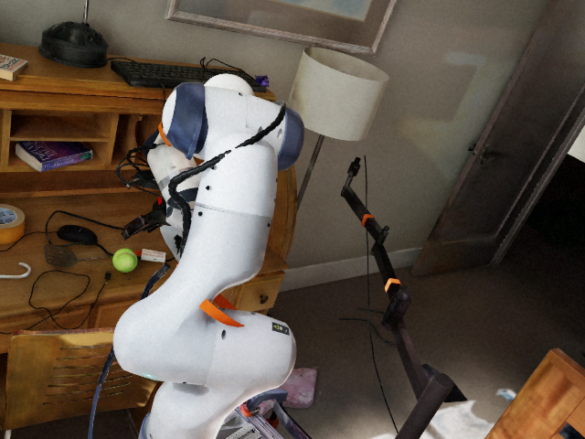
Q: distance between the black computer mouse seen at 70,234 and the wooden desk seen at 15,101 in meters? 0.38 m
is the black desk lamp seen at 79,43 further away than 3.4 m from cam no
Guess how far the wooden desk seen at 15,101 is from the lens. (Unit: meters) 1.23 m
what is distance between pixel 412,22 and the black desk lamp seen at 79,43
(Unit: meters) 1.41 m
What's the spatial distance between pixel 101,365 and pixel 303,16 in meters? 1.35 m
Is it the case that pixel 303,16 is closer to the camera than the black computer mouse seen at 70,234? no
